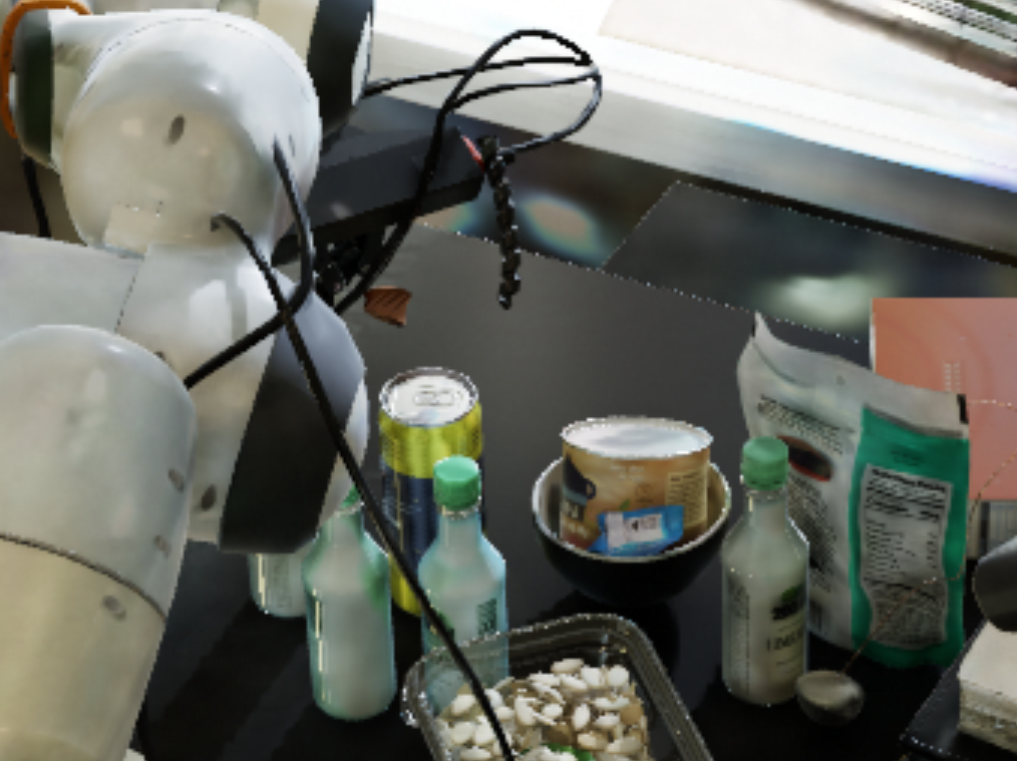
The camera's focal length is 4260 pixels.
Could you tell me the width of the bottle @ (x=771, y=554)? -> 0.05 m
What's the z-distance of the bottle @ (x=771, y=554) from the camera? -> 2.33 m
